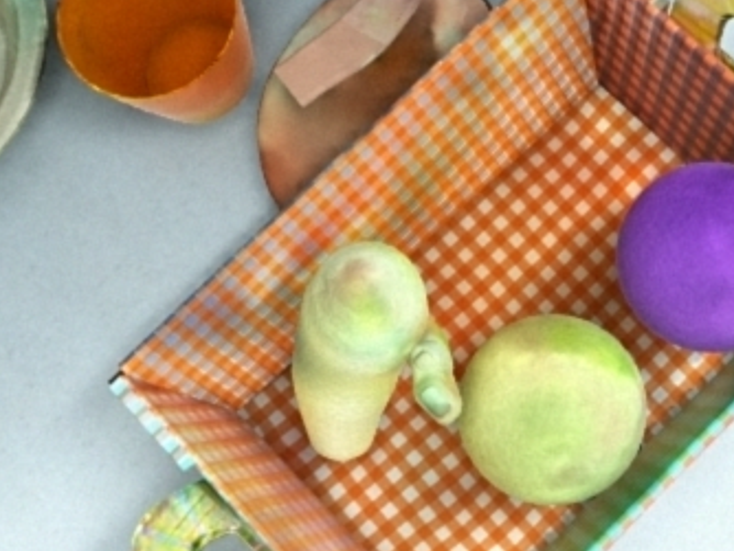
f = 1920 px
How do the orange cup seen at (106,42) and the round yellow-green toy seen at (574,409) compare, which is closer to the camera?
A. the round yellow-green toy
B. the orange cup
A
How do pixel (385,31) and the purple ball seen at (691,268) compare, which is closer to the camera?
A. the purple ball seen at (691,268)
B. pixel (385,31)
A
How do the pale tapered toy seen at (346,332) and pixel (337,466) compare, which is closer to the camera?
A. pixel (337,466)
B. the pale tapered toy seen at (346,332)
B
